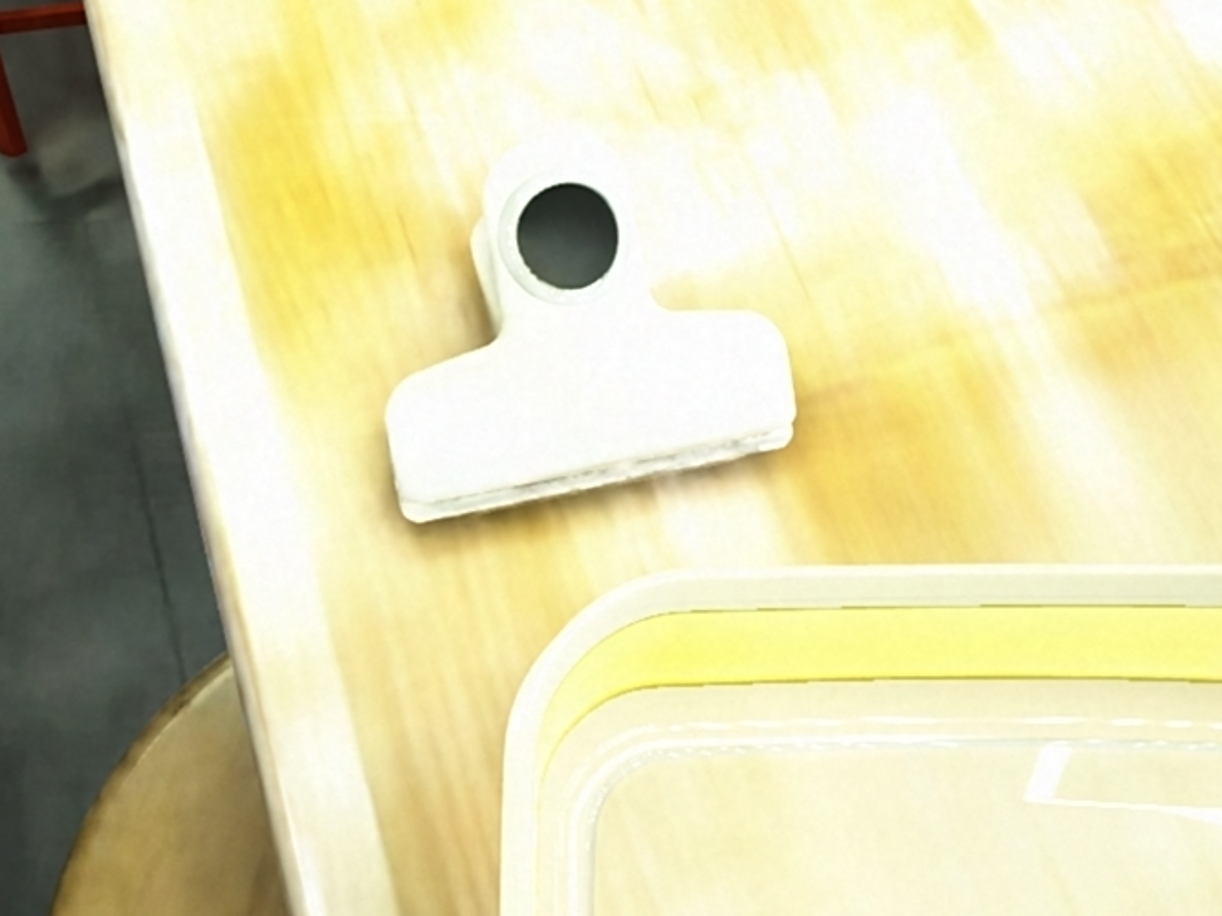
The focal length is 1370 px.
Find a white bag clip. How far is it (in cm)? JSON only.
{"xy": [501, 444], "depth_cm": 28.6}
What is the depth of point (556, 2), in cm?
36.4
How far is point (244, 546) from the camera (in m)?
0.297
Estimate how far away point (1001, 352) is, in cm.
33.0
